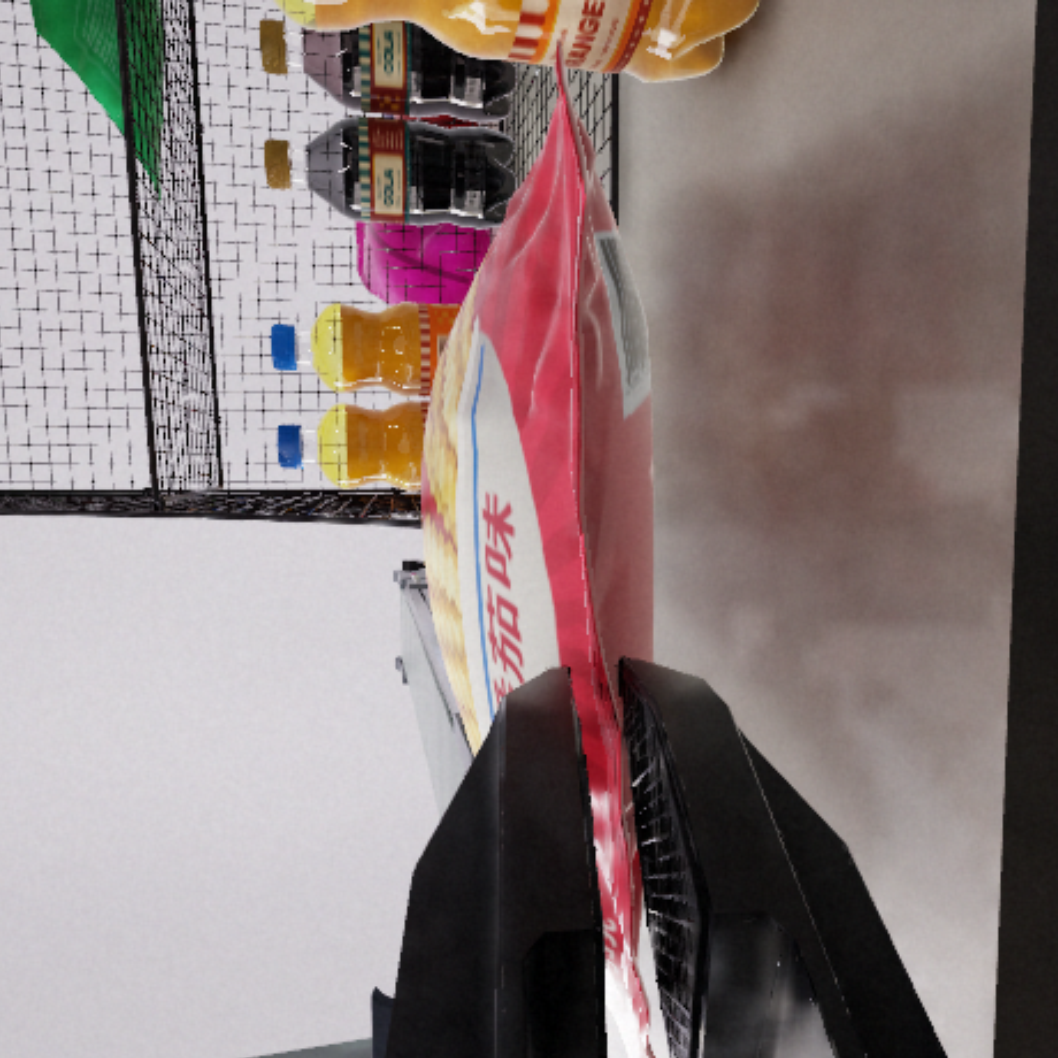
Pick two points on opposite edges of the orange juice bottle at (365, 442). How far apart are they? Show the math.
Real size: about 5.1 cm
Edge pixels: (365, 407), (365, 485)
Size in the image = 485 - 407 = 78 px
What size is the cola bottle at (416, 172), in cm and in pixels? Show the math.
Real size: about 14.0 cm
Edge pixels: (289, 165), (514, 178)
Size in the image = sqrt((514 - 289)^2 + (178 - 165)^2) = 225 px
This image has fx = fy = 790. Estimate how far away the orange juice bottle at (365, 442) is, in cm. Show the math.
Distance from the camera = focal length * real size / size in the image = 790 * 5.1 / 78 = 51.7 cm
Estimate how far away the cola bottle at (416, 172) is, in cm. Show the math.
Distance from the camera = focal length * real size / size in the image = 790 * 14.0 / 225 = 49.2 cm
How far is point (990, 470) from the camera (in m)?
0.140
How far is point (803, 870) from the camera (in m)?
0.066
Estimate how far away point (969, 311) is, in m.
0.143
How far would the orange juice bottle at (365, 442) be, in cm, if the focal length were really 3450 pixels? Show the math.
Distance from the camera = focal length * real size / size in the image = 3450 * 5.1 / 78 = 225.6 cm
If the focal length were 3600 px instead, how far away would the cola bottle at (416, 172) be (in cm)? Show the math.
Distance from the camera = focal length * real size / size in the image = 3600 * 14.0 / 225 = 224.0 cm
